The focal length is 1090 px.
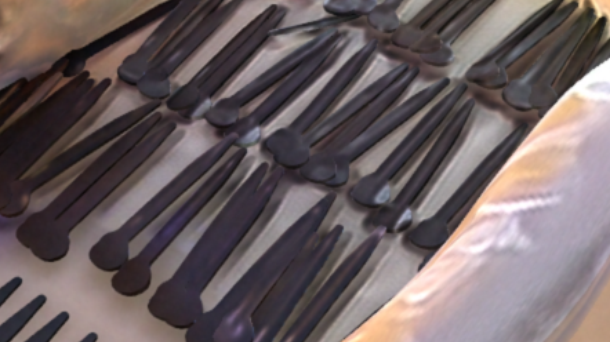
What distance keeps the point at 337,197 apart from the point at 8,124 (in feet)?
0.56

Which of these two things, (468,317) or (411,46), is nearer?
(468,317)

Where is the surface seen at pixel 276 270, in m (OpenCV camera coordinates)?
(-0.013, 0.045, 0.494)

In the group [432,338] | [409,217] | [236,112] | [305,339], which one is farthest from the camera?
[236,112]

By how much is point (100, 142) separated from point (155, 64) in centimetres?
6.6

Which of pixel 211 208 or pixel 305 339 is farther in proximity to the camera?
pixel 211 208

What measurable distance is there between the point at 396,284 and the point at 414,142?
0.08 m

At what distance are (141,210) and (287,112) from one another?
0.10m

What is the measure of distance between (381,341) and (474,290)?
1.09 inches

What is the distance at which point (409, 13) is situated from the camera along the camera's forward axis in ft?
2.04

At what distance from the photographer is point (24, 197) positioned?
523 mm

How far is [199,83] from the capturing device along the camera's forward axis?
0.58m

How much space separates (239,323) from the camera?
476mm

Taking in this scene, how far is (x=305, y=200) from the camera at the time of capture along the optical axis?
534mm

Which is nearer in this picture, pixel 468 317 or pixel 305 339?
pixel 468 317

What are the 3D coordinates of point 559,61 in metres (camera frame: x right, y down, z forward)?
(0.137, -0.059, 0.588)

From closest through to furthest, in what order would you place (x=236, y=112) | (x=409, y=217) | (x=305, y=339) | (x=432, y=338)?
1. (x=432, y=338)
2. (x=305, y=339)
3. (x=409, y=217)
4. (x=236, y=112)

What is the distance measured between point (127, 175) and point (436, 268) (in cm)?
28.8

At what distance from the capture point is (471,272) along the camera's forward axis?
27.0 cm

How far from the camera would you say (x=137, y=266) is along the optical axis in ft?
1.63

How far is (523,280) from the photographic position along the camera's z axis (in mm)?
269

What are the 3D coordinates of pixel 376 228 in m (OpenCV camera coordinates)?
(0.034, 0.027, 0.520)

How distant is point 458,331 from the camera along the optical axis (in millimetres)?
259
